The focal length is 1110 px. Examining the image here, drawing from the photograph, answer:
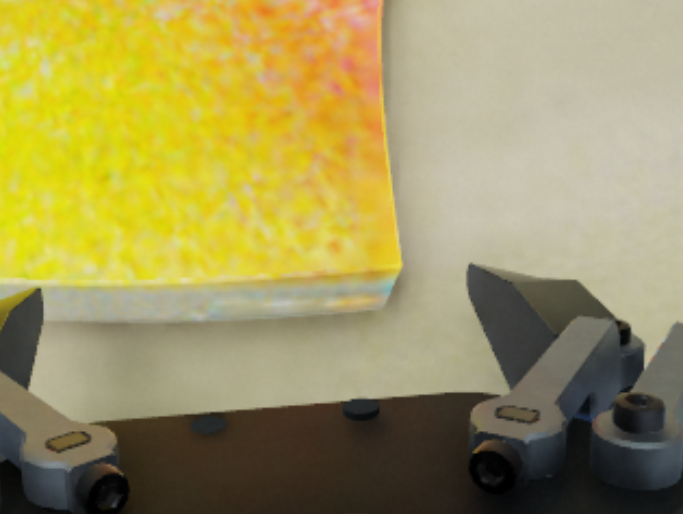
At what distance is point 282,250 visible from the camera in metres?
0.262

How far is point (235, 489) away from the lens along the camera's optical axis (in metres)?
0.128

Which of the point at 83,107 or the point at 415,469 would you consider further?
the point at 83,107

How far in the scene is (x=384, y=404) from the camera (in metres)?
0.148

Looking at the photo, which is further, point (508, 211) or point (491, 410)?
point (508, 211)

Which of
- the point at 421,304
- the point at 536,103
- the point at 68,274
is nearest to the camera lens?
the point at 68,274

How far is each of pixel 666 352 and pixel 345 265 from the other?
0.397ft

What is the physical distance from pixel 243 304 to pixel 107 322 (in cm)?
3.9

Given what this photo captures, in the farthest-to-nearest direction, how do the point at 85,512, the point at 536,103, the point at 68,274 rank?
the point at 536,103
the point at 68,274
the point at 85,512

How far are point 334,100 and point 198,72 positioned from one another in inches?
1.42

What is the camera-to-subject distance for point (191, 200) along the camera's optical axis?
0.267 metres

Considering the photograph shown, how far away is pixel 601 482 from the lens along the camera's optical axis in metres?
0.127

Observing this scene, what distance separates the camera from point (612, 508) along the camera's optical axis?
0.121 meters

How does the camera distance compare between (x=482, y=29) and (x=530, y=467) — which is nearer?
(x=530, y=467)

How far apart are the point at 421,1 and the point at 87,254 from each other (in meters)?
0.132

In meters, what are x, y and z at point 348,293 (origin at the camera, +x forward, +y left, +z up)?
(0.277, -0.002, -0.009)

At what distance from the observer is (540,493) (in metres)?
0.125

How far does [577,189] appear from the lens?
1.032ft

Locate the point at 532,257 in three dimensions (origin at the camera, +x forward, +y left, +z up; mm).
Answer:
(307, -52, 0)

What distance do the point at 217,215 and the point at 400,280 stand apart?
0.196ft

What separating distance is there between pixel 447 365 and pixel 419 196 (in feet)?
0.158

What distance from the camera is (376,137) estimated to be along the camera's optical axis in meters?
0.278

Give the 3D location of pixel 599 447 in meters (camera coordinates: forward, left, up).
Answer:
(0.127, -0.029, -0.021)
